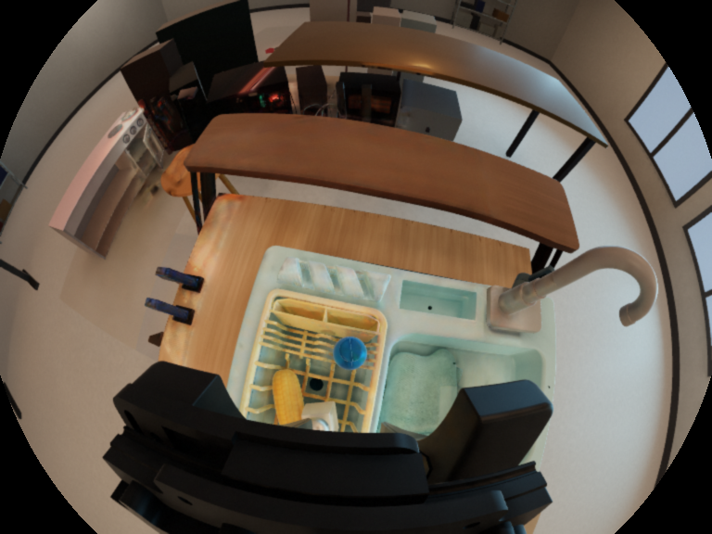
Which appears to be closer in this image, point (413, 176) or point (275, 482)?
point (275, 482)

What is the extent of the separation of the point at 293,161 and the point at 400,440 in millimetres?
351

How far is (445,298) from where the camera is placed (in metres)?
0.31

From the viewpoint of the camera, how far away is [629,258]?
0.356 ft

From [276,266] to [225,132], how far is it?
0.27m

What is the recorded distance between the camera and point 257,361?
0.771 feet

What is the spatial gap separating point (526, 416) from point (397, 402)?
0.896 ft

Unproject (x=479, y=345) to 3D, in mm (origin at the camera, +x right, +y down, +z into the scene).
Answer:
(147, 93, 271)

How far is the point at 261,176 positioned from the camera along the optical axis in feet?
1.07

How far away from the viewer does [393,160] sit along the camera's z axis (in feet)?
1.09

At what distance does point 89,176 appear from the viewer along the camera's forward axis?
86.6 centimetres

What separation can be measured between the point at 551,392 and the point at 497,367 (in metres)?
0.09

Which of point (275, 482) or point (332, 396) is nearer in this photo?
point (275, 482)

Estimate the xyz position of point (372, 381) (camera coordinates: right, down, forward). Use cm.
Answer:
(1.6, 11.2, 23.3)

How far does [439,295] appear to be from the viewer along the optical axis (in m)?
0.31

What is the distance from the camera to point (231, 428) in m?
0.03

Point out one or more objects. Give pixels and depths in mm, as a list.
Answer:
- blue bottle [353,347]: 184 mm
- yellow dish rack [328,311]: 265 mm
- toy sink basin [480,350]: 301 mm
- faucet spout [609,256]: 123 mm
